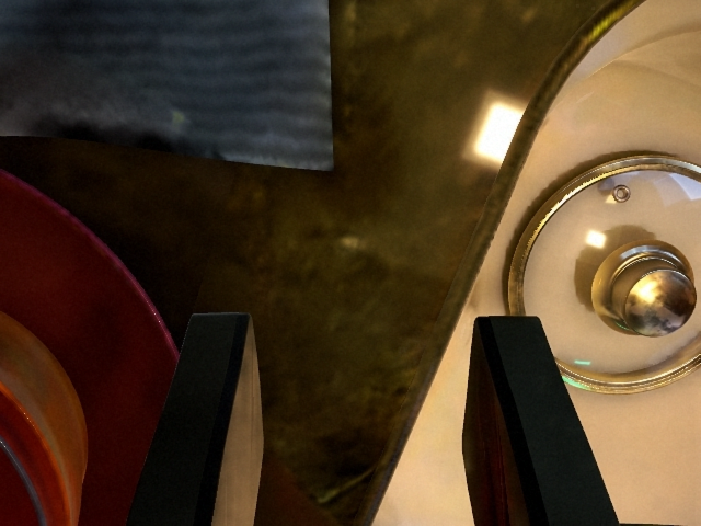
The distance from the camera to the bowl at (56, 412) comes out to 8.1 in.
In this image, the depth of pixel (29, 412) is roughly 7.5 in.
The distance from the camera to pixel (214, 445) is 2.5 in.
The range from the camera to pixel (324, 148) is 8.6 in.
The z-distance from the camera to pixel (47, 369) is 8.6 in.
